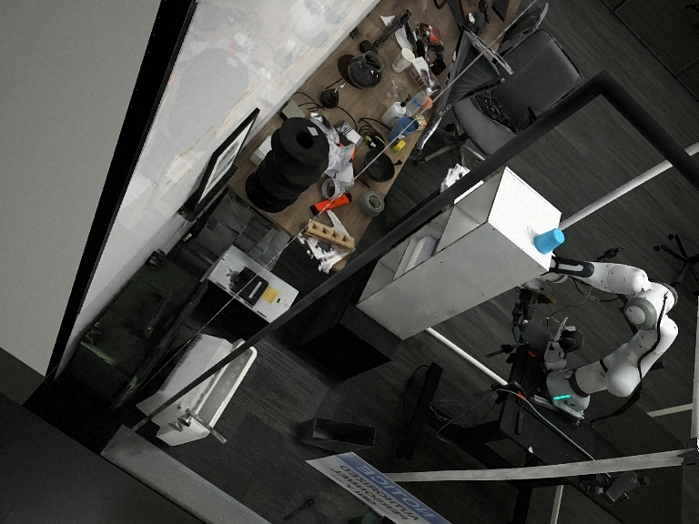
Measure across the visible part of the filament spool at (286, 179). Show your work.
True span ≈ 18.6 cm
Edges: (264, 160), (301, 192)
Span in pixels = √((301 − 264)² + (192 − 160)²) = 49 px
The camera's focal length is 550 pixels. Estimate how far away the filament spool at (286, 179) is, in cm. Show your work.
Depth = focal length × true span ÷ span in pixels = 550 × 18.6 ÷ 49 = 208.8 cm
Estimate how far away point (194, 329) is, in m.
2.67
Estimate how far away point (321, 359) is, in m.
2.91
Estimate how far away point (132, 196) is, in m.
1.09
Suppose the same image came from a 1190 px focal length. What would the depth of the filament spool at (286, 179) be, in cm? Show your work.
Depth = focal length × true span ÷ span in pixels = 1190 × 18.6 ÷ 49 = 451.7 cm
